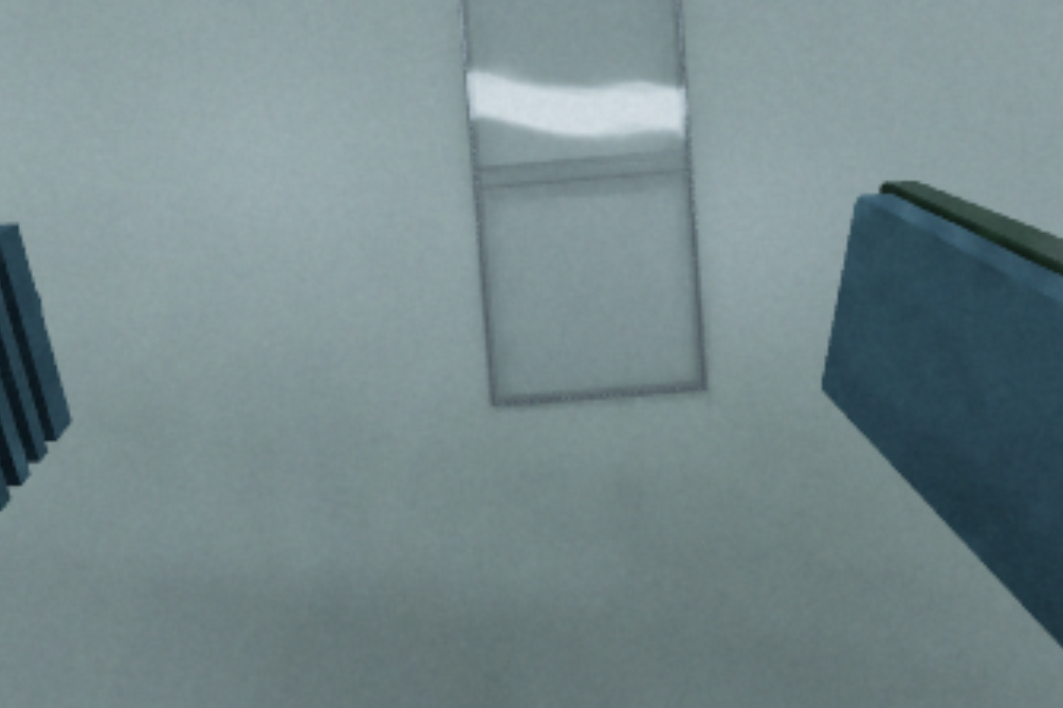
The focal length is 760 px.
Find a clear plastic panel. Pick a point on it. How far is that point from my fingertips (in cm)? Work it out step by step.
Where the fingertips would meet: pixel (431, 312), depth ≈ 8.2 cm
Clear plastic panel: pixel (556, 52), depth ≈ 17.5 cm
Ahead = object depth − fingertip depth = 17.5 − 8.2 = 9.3 cm
Right of the fingertips ≈ 3.0 cm
Down from the fingertips ≈ -5.9 cm
Distance = √(ahead² + right² + down²) = √(9.3² + 3.0² + (-5.9)²) = 11.4 cm
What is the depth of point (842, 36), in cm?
18.0
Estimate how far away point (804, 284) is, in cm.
17.9
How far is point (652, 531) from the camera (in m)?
0.179
